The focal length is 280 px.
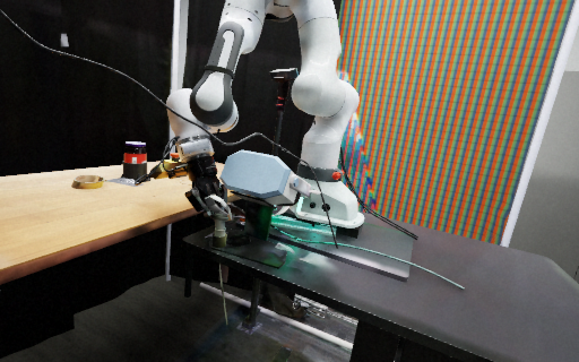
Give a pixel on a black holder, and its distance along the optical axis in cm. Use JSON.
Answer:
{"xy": [131, 170], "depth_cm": 101.4}

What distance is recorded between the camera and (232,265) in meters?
0.61

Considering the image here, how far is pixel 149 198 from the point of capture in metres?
0.87

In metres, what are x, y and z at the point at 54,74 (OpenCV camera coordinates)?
(-0.933, -0.425, 1.128)

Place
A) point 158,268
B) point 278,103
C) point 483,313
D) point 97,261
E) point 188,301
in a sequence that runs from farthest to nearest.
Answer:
point 158,268 → point 188,301 → point 97,261 → point 278,103 → point 483,313

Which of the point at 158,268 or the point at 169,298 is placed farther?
the point at 158,268

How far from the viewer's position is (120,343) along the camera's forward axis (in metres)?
1.37

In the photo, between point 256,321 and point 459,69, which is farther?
point 256,321

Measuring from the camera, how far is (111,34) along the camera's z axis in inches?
53.26

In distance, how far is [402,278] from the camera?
2.003 feet

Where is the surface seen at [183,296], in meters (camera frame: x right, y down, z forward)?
(-0.656, 0.719, 1.760)

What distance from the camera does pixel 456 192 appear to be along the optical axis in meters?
1.39

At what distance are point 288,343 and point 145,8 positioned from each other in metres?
1.91

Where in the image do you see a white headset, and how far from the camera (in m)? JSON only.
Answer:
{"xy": [250, 177], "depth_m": 0.610}

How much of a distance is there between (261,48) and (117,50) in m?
0.71

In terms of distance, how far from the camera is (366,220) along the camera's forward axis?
1000 mm

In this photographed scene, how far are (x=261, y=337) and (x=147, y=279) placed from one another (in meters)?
0.87

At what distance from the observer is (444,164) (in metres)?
1.39

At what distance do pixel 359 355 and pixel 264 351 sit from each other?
40.75 inches
